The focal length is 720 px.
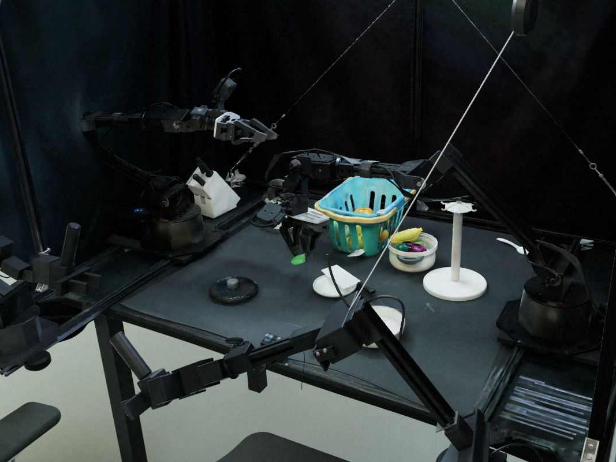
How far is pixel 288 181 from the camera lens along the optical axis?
5.174 ft

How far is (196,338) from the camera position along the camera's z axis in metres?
1.481

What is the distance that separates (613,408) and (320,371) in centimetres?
50.7

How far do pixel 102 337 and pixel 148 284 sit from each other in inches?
8.98

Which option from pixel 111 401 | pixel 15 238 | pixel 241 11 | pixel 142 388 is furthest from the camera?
pixel 241 11

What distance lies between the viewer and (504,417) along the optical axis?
1.212 m

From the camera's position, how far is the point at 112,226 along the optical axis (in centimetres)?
189.1

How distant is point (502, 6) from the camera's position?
1.656 m

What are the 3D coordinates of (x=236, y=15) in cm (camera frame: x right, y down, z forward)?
(-20.1, -60.8, 202.0)

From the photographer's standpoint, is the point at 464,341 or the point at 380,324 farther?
the point at 464,341

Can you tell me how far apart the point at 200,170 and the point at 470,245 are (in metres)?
0.750

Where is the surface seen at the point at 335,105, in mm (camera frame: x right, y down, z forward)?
(76, -346, 1975)

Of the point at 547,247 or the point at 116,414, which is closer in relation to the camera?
the point at 547,247

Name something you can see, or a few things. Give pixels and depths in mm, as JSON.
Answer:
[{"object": "white utensil stand", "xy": [439, 283], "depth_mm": 1600}, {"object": "dark pot lid", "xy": [242, 288], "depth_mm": 1613}]

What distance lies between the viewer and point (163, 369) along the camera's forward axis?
110.6 cm

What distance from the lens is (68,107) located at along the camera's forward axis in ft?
5.405

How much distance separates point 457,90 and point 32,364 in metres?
1.166

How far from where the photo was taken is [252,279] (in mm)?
1655
